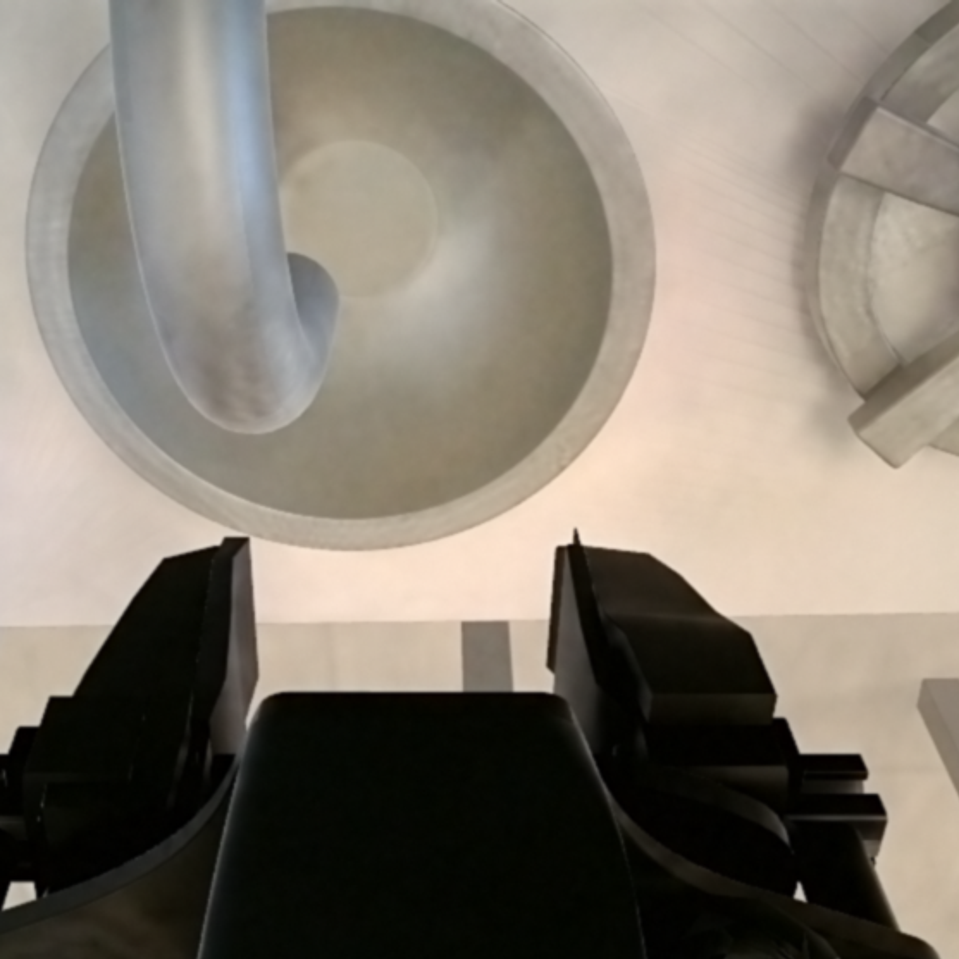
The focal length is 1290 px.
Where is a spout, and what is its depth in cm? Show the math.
Pixel: (210, 279)
Edge pixels: (132, 230), (278, 193)
Apparent span = √((278 − 132)² + (230 − 193)²) = 151 px
True span ≈ 1.9 cm
Distance from the camera = focal length × true span ÷ apparent span = 1290 × 1.9 ÷ 151 = 16.2 cm
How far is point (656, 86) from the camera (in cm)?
30.6
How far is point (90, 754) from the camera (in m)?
0.131
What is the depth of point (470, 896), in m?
0.085
